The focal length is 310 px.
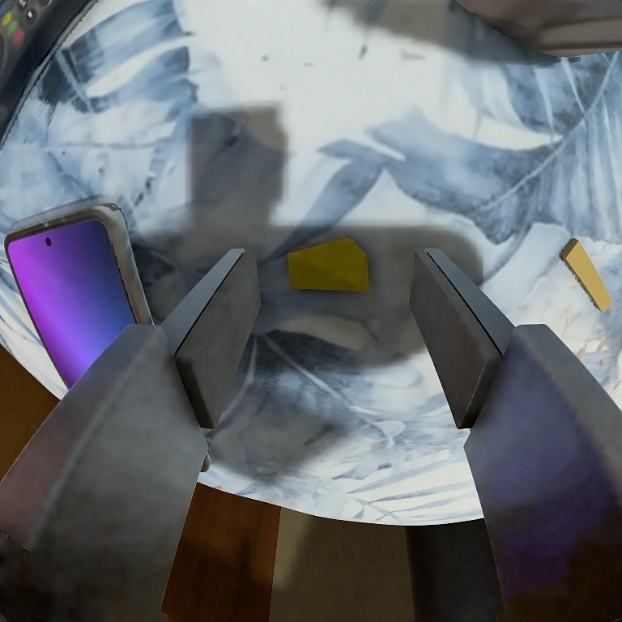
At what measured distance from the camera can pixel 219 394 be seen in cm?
5.6

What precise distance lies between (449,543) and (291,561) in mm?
554

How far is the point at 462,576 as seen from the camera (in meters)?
0.303

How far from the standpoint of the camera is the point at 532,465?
1.19 inches

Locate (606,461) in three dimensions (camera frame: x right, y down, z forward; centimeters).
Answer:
(2.9, 1.5, 1.8)

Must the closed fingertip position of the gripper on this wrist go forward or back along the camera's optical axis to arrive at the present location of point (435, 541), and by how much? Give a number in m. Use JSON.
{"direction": "forward", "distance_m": 0.284}

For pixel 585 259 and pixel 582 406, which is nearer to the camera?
pixel 582 406

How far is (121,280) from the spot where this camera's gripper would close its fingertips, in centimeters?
7.7

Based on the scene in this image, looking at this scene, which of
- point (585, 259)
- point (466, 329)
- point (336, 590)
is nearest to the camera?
point (466, 329)

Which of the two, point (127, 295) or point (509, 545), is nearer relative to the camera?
point (509, 545)

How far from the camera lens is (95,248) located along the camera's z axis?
93mm

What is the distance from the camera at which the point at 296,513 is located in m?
0.830

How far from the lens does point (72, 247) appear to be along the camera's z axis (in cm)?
9.2

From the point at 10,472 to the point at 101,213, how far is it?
94 mm

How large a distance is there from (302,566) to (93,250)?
948 millimetres

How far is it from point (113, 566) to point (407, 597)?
3.284 feet

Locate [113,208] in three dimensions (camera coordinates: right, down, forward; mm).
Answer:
(-69, -36, 90)

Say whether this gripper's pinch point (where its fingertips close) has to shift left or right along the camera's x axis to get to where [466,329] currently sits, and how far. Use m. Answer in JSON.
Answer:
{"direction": "right", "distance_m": 0.020}

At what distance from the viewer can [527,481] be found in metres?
0.030

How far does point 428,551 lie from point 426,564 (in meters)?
0.024

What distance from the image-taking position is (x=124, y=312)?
0.106 metres

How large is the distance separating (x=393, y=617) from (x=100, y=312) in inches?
38.65

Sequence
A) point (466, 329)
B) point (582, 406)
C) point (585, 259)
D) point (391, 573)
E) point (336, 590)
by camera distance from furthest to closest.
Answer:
point (391, 573) → point (336, 590) → point (585, 259) → point (466, 329) → point (582, 406)

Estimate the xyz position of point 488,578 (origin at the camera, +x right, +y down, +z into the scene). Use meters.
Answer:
(0.264, 0.397, 0.288)

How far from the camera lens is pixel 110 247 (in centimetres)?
9.2

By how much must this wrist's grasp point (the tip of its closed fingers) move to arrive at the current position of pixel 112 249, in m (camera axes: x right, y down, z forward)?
(-0.076, -0.012, 0.004)

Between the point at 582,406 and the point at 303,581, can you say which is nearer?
the point at 582,406
